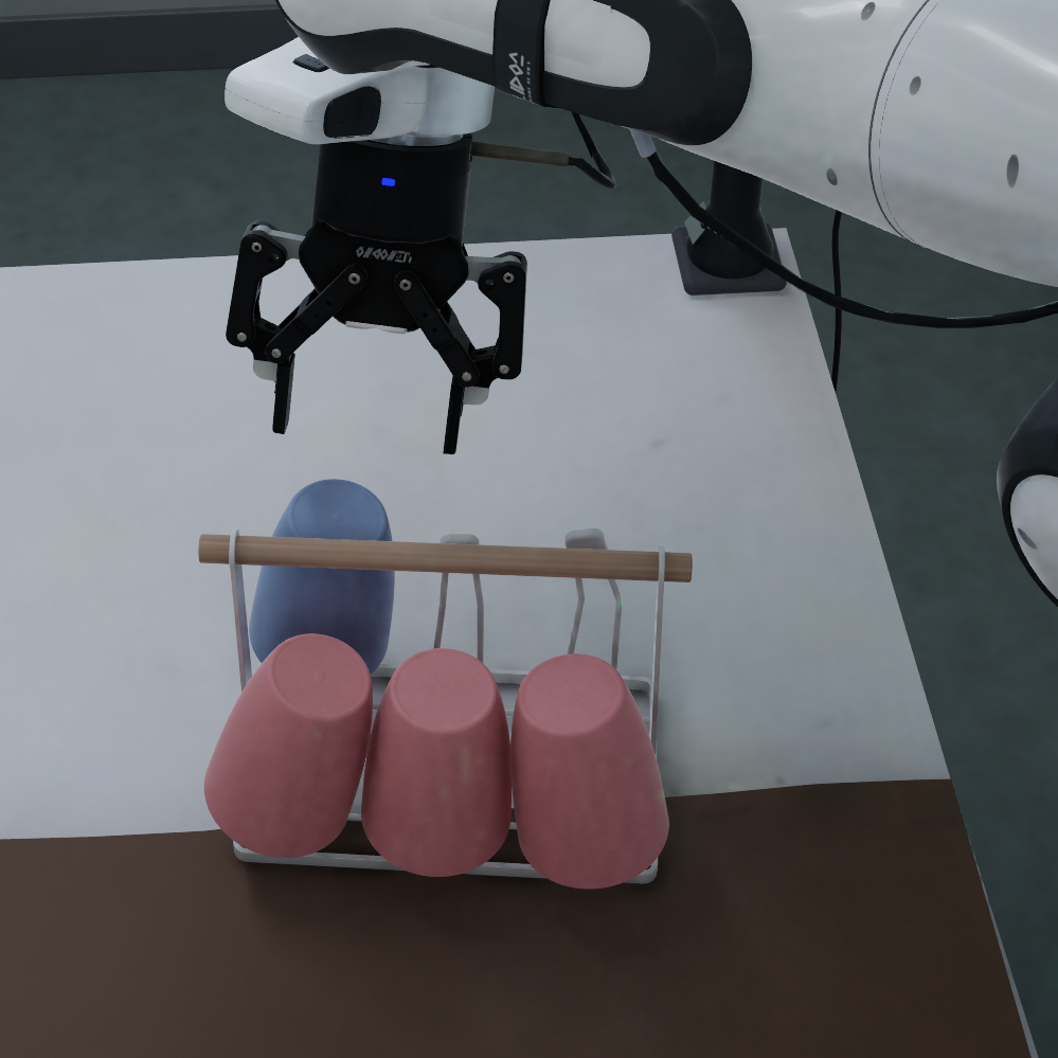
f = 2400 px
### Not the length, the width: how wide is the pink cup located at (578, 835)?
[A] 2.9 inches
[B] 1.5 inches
[A] 2.9 inches

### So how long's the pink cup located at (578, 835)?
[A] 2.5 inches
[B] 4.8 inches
[B] 4.8 inches

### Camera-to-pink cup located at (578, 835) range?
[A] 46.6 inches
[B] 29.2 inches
[A] 46.6 inches

